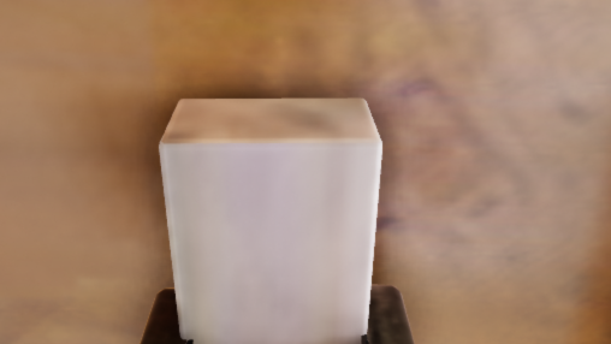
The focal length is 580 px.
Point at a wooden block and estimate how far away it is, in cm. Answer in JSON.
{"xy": [276, 189], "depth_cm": 6.5}
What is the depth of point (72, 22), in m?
0.075
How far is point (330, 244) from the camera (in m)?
0.069
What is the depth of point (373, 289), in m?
0.084
